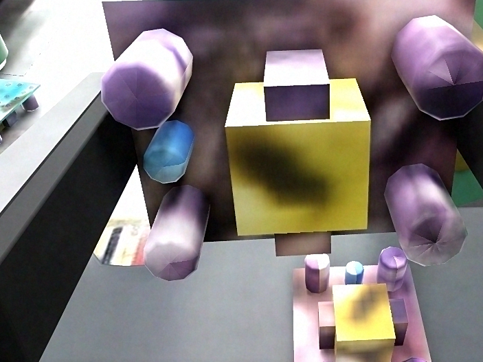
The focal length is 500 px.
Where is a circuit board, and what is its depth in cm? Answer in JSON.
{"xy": [299, 115], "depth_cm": 6.2}
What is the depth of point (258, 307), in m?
0.17
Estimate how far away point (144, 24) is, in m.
0.07
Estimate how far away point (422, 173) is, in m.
0.08
